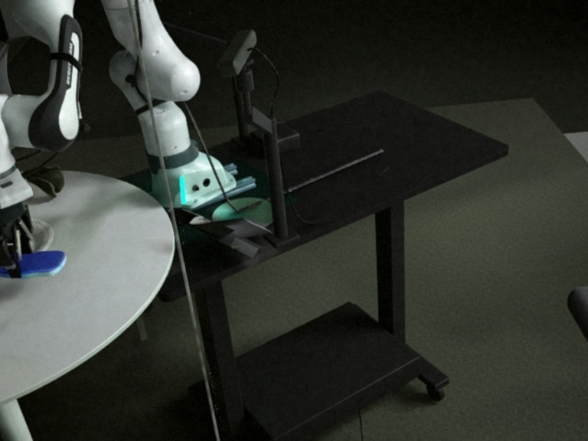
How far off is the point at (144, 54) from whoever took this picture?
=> 1.7 m.
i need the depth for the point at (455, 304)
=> 3.0 m.
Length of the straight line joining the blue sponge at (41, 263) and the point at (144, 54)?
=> 0.5 m.
